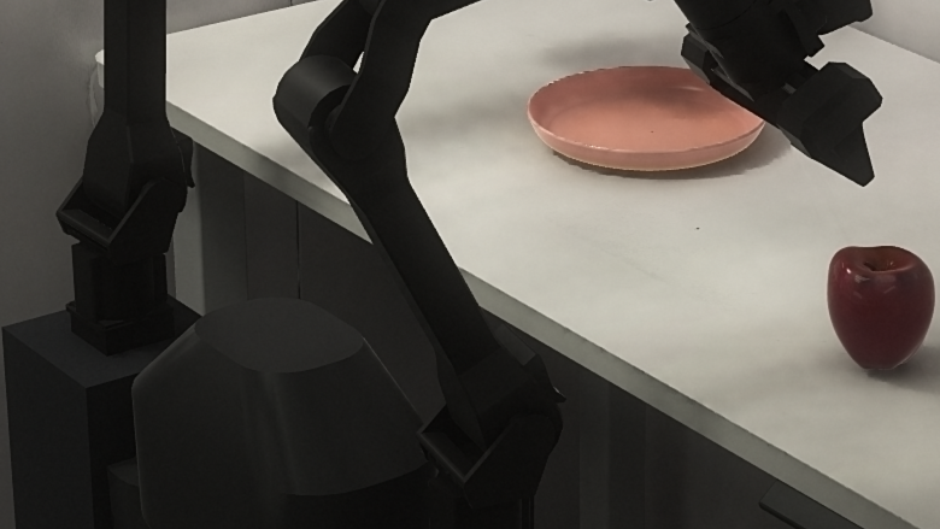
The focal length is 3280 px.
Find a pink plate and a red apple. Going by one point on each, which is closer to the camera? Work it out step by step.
Pink plate: at (600, 106), depth ≈ 277.5 cm
Red apple: at (894, 295), depth ≈ 225.2 cm
Comparison: 225.2 < 277.5
Closer: red apple
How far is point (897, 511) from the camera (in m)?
2.107
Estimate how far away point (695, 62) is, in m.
2.255
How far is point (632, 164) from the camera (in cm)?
262.8
